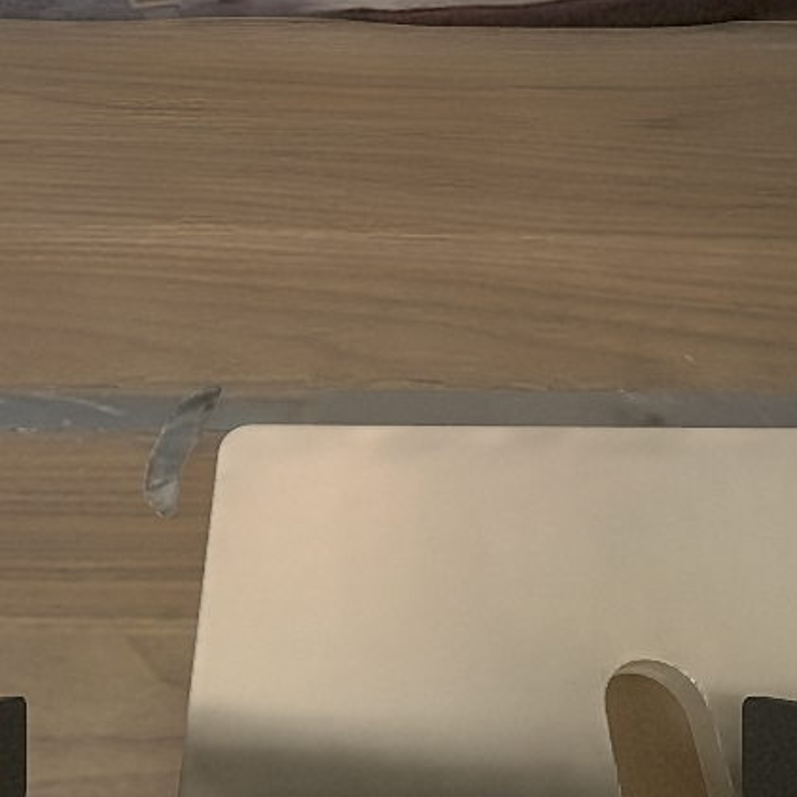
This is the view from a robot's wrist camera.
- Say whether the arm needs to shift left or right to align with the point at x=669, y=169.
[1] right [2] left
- 1
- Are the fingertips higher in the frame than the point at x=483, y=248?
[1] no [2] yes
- 1
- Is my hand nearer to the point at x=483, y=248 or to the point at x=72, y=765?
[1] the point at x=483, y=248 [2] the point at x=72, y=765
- 2
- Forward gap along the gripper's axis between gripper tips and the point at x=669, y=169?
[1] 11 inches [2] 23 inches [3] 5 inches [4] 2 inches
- 1
